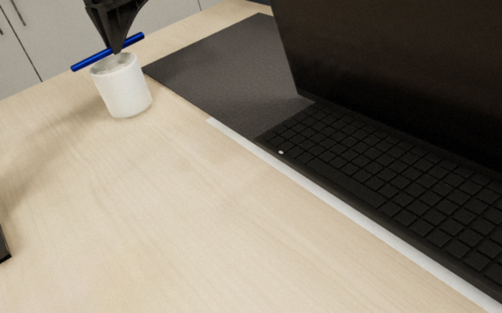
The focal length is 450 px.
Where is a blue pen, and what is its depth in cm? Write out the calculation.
Pixel: (93, 58)
Opposite edges: (71, 70), (112, 49)
Span in pixels = √((112 − 71)² + (70 − 49)²) = 46 px
Real span ≈ 7.6 cm
Distance = focal length × real span / span in pixels = 450 × 7.6 / 46 = 74.3 cm
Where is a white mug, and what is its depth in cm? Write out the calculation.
Pixel: (116, 87)
Opposite edges: (101, 96), (143, 75)
Span in pixels = √((143 − 101)² + (96 − 75)²) = 47 px
Real span ≈ 8.0 cm
Distance = focal length × real span / span in pixels = 450 × 8.0 / 47 = 76.6 cm
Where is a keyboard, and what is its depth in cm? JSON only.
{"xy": [468, 212], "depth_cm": 43.9}
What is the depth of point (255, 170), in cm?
59.5
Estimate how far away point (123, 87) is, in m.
0.749
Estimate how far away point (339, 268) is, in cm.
44.3
